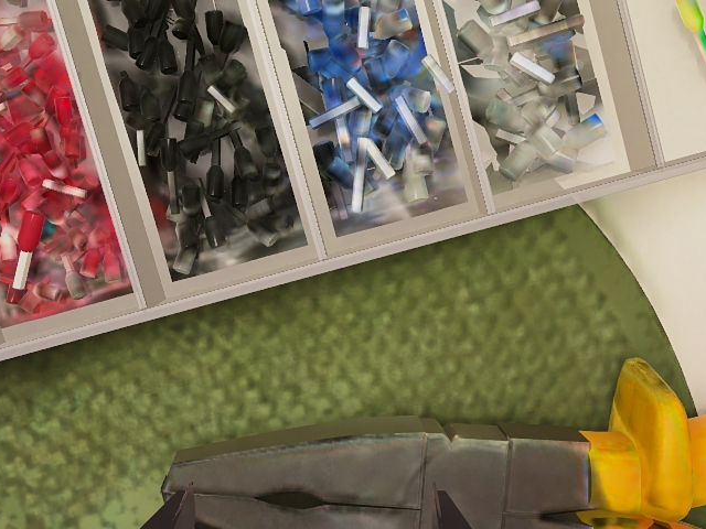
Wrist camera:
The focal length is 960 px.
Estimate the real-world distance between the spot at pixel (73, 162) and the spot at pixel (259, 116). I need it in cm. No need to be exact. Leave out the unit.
4
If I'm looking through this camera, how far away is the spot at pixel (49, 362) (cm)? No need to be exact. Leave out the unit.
21
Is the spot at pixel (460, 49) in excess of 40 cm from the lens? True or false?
False
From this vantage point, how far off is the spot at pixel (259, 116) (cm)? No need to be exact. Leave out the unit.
19
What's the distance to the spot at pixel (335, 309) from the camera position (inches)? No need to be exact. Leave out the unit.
8
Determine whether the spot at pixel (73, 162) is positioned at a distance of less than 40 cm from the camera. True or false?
True
